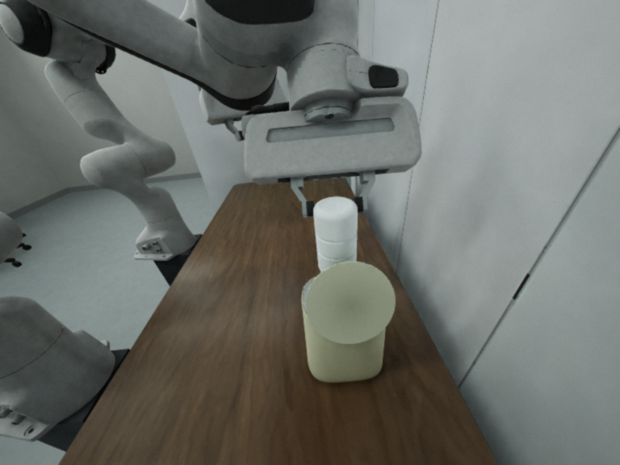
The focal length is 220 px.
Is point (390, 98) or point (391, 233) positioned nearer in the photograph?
point (390, 98)

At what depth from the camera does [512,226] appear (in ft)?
0.979

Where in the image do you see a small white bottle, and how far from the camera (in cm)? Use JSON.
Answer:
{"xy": [341, 225], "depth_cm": 23.8}

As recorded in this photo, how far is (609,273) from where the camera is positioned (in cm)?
20.0

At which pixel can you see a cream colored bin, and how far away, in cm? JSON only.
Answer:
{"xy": [351, 346], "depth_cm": 29.2}

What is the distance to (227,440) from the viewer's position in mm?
319

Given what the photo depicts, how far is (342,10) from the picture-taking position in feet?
0.745

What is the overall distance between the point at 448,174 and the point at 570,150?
0.217 m

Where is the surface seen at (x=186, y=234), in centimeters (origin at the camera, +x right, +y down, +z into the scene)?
(-47.7, 0.8, 85.6)

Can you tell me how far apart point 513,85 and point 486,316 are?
0.331m

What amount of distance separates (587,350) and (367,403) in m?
0.264

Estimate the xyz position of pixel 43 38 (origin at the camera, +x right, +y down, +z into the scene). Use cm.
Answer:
(-62.5, -45.5, 52.2)

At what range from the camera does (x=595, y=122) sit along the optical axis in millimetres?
201

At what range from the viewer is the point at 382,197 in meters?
0.868

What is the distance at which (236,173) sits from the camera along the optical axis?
3.929ft

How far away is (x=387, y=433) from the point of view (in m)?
0.308

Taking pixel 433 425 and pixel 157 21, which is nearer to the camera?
pixel 157 21

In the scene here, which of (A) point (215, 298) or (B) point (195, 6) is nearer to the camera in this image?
(B) point (195, 6)

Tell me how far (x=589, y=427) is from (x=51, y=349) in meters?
0.770
